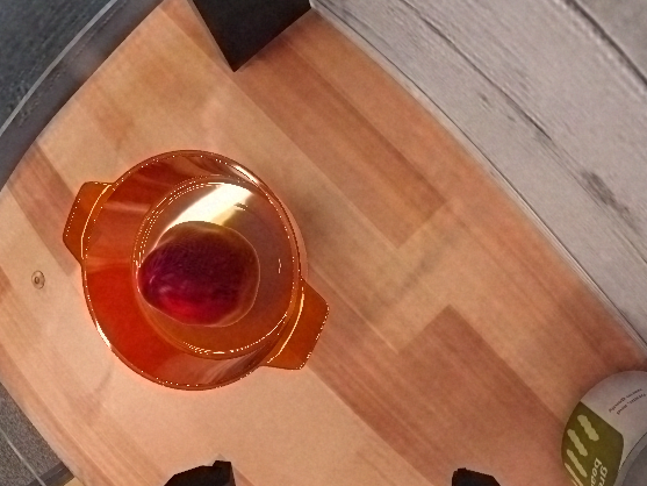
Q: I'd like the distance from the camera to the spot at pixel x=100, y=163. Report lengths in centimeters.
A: About 20.3 cm.
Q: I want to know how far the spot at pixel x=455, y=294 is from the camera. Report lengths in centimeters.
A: Approximately 18.7 cm.
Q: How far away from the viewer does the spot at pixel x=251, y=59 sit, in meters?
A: About 0.197 m from the camera.
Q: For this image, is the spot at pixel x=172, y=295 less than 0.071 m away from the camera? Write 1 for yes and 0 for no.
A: 0
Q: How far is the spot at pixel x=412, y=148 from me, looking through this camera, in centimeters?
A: It's roughly 18.9 cm from the lens.
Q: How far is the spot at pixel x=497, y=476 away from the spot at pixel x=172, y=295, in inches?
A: Roughly 6.1 in in a straight line.
